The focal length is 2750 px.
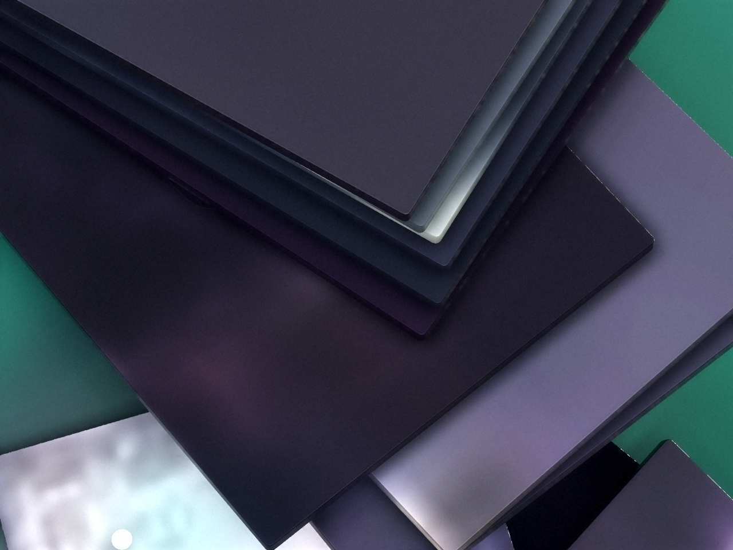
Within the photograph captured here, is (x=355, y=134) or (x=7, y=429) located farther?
(x=7, y=429)

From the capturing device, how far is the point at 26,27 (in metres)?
1.379

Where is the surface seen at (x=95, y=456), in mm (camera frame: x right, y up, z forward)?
(-140, -94, 1422)

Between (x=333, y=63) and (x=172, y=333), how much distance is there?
6.08 inches

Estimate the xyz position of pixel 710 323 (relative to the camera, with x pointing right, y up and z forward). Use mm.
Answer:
(170, -24, 1361)

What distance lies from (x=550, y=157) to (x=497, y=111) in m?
0.047

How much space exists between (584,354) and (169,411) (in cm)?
20.6

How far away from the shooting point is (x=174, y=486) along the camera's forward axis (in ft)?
4.646

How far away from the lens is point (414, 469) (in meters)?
1.335

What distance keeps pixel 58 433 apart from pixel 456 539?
0.241 meters

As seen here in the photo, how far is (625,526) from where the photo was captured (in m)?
1.421

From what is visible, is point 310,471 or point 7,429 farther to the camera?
point 7,429

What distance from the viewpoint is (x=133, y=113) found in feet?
4.496

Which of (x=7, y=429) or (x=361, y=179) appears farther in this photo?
(x=7, y=429)

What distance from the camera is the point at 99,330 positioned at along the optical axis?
4.444 feet

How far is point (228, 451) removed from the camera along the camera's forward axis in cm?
133.0

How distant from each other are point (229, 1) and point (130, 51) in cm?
5.5

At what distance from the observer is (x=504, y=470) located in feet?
4.377

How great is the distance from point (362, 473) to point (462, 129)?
0.173 meters

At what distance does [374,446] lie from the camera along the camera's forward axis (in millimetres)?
1330

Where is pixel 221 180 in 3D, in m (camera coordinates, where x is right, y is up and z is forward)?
(-0.072, 0.047, 1.368)
